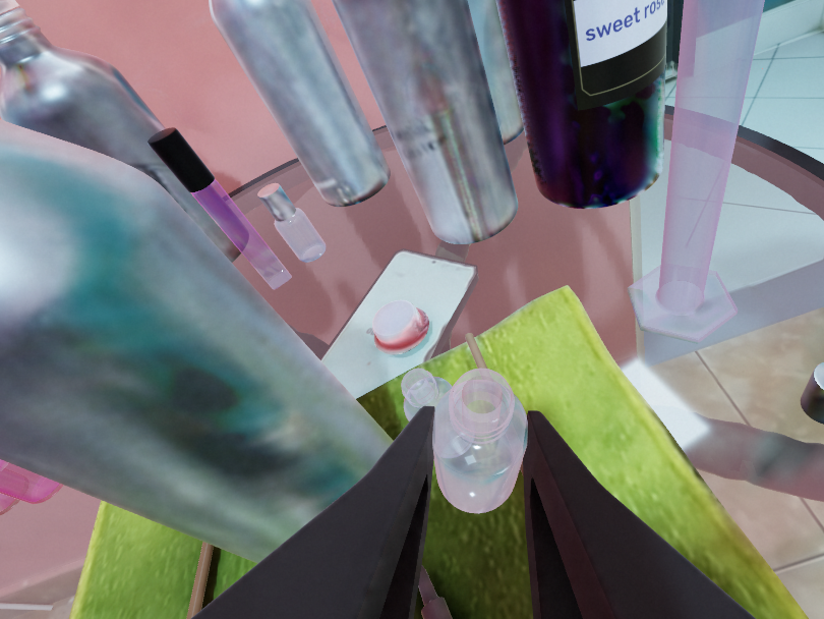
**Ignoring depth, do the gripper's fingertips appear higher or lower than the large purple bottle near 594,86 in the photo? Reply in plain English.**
In the photo, the gripper's fingertips appear lower than the large purple bottle near 594,86.

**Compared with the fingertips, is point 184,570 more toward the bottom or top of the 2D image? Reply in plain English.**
Point 184,570 is nearer the bottom of the 2D image than the fingertips.

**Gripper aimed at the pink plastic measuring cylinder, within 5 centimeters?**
no

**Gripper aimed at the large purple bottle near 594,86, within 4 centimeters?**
no

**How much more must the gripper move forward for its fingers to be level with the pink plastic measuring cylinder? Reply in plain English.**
7.6 centimeters along the approach axis.

